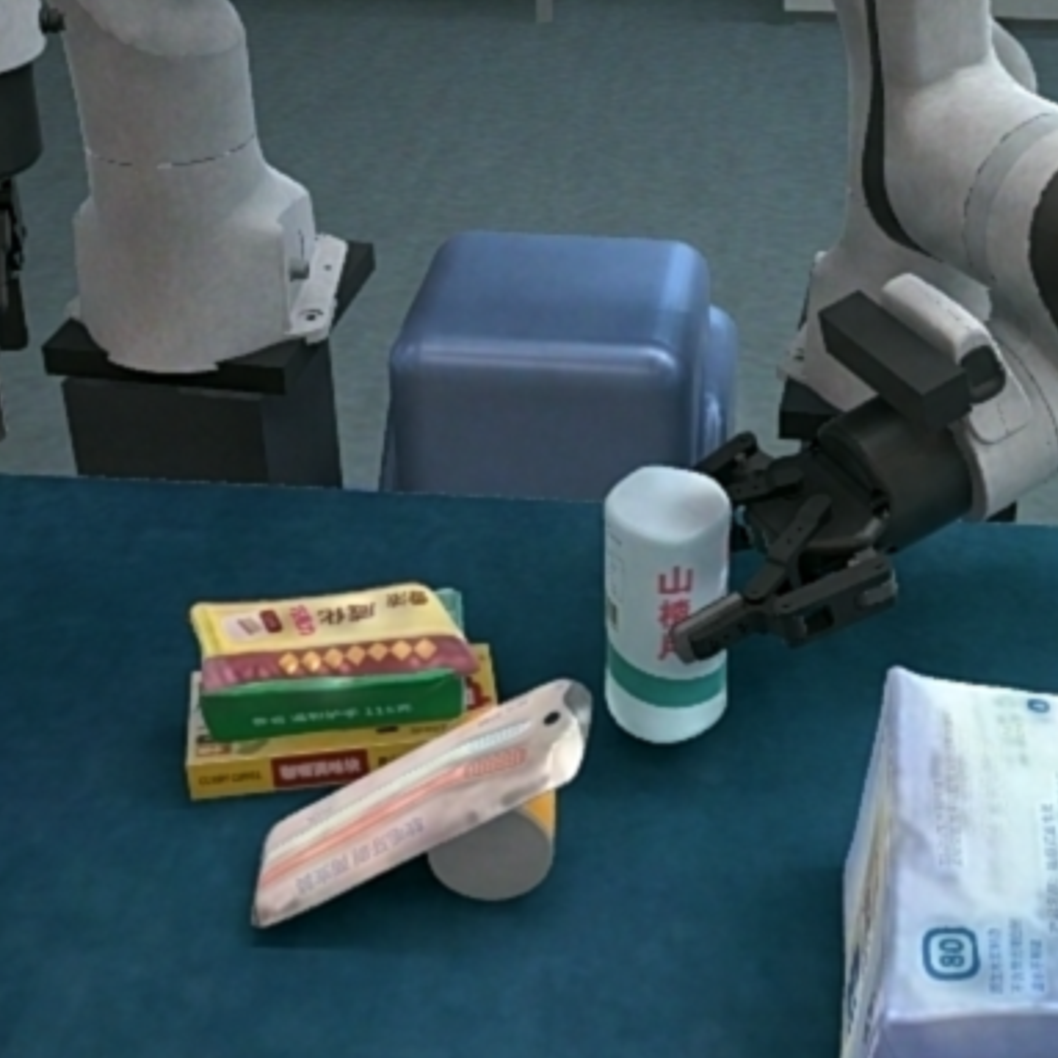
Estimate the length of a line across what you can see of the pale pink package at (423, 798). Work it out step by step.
True span ~ 16.7 cm
Endpoints: (257, 882), (590, 715)
Span in the image = sqrt((590 - 257)**2 + (882 - 715)**2) = 373 px
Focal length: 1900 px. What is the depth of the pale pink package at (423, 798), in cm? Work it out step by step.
Depth = focal length * true span / span in the image = 1900 * 16.7 / 373 = 85.1 cm
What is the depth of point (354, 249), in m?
1.415
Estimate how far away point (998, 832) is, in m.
0.738
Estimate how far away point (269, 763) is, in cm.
91.1
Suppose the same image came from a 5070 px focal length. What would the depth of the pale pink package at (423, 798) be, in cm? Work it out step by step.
Depth = focal length * true span / span in the image = 5070 * 16.7 / 373 = 227.0 cm
